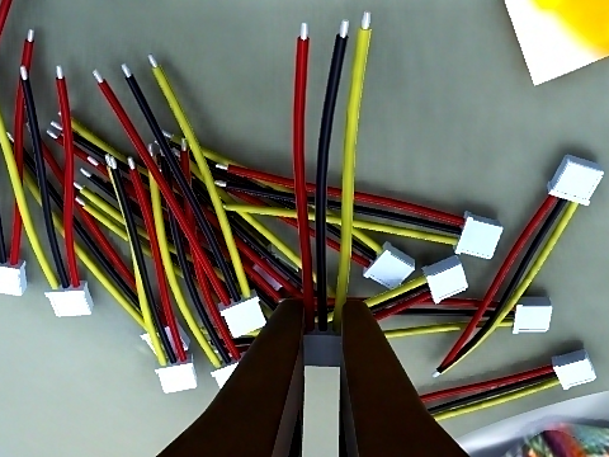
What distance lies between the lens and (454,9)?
0.388 ft

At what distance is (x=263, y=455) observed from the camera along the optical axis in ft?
0.240

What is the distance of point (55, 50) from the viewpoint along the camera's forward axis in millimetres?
124

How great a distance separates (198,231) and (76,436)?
64 mm

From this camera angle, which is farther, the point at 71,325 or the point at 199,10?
the point at 71,325

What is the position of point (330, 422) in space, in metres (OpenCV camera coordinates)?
(0.005, 0.040, 0.171)

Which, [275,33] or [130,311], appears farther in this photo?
[130,311]

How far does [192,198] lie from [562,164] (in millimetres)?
59

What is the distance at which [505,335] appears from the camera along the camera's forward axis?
15.5 centimetres

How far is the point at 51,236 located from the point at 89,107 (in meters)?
0.024

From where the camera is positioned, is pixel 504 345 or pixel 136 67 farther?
pixel 504 345

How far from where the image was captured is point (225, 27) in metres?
0.121

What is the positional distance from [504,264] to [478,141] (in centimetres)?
2.4

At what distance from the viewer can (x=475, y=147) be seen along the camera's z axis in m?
0.132

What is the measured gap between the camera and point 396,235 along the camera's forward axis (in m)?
0.142

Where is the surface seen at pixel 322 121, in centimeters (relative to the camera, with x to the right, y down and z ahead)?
(0.2, -1.2, 9.6)

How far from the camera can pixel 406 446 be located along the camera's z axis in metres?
0.075
